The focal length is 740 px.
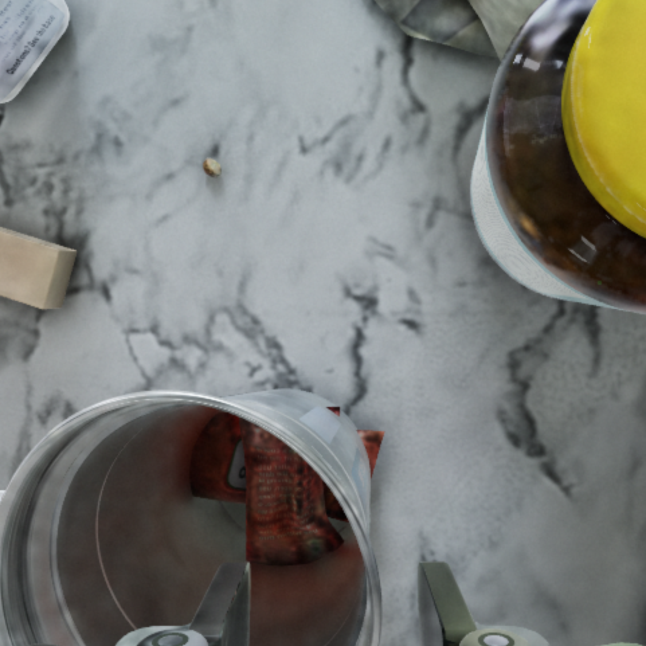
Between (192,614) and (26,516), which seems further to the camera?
(192,614)

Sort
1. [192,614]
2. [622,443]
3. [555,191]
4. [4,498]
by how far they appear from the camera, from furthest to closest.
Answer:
[622,443]
[192,614]
[4,498]
[555,191]

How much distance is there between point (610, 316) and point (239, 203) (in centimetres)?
14.9

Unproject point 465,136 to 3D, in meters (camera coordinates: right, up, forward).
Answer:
(0.054, 0.071, 0.277)

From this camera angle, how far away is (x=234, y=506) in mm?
300

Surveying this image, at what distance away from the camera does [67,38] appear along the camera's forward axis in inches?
11.90

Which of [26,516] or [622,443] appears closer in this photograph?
[26,516]

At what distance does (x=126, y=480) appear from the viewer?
23.4 cm

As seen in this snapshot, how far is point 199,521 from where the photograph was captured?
0.922 ft

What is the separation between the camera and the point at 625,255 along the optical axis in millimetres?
145

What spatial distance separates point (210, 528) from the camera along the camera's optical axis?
0.28 m

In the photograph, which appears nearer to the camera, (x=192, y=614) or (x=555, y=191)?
(x=555, y=191)

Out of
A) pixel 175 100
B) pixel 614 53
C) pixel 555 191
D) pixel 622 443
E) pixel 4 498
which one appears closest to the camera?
pixel 614 53

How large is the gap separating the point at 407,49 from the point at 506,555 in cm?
19.8

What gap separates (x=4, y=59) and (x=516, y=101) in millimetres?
216

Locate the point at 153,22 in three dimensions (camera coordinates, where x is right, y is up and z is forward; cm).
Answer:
(-6.9, 12.2, 29.6)

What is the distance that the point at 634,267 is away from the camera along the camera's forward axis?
14.6cm

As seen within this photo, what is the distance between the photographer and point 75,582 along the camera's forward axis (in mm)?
209

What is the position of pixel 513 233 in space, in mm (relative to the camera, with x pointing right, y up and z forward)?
(43, 20, 165)

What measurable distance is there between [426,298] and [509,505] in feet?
0.28

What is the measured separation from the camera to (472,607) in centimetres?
28.8

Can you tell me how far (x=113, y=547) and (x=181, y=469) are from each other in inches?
1.93

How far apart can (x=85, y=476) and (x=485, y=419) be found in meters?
0.15
